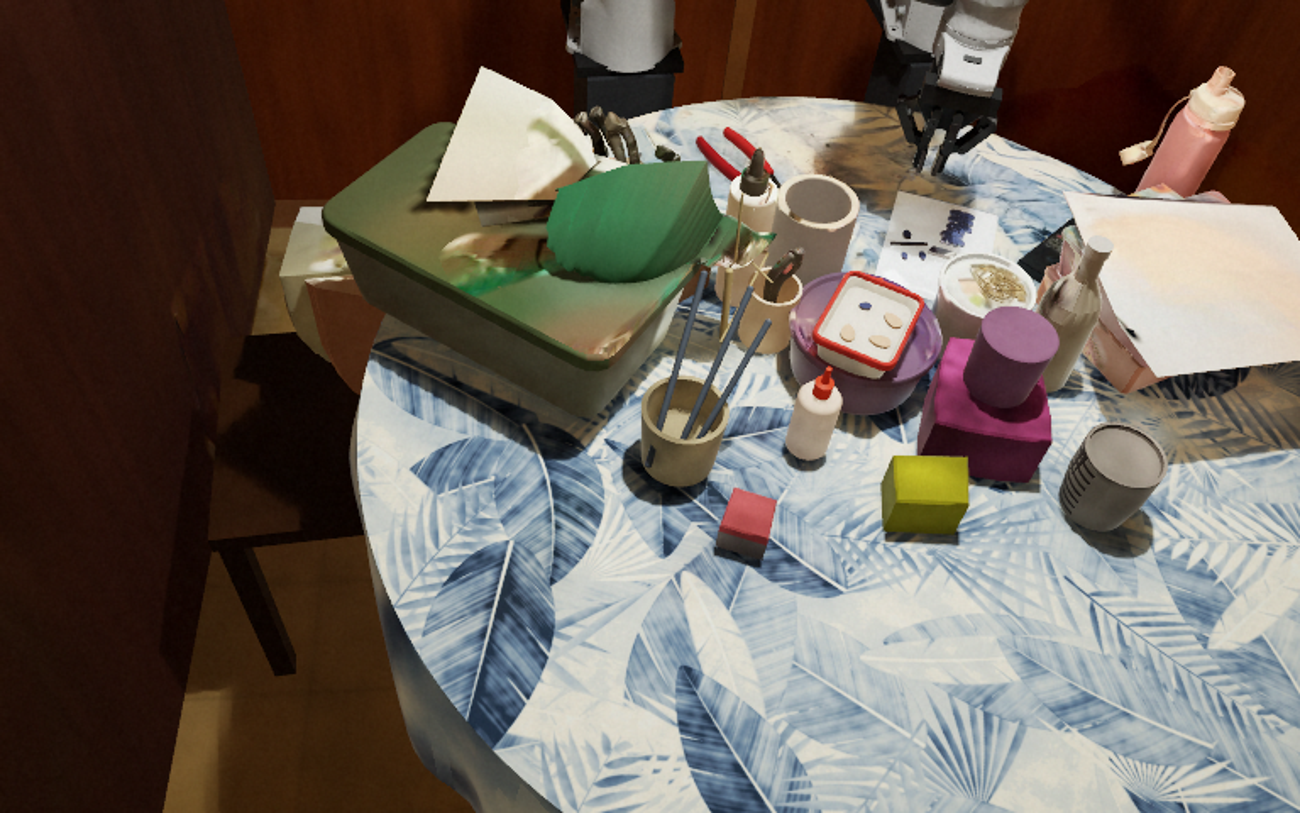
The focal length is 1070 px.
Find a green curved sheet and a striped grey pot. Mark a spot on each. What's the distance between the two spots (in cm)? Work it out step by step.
Green curved sheet: at (605, 214), depth ≈ 115.0 cm
Striped grey pot: at (1092, 478), depth ≈ 114.5 cm
Offset across the image ≈ 59.2 cm
Depth offset = 115.0 - 114.5 = 0.5 cm
Total distance = √(offset across the image² + depth offset²) = √(59.2² + 0.5²) = 59.2 cm
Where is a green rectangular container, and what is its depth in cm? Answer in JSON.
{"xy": [484, 271], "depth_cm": 118.2}
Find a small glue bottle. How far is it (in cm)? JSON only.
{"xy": [811, 427], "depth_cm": 119.0}
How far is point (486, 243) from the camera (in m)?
1.211
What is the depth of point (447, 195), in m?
1.237
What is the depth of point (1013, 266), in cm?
131.4
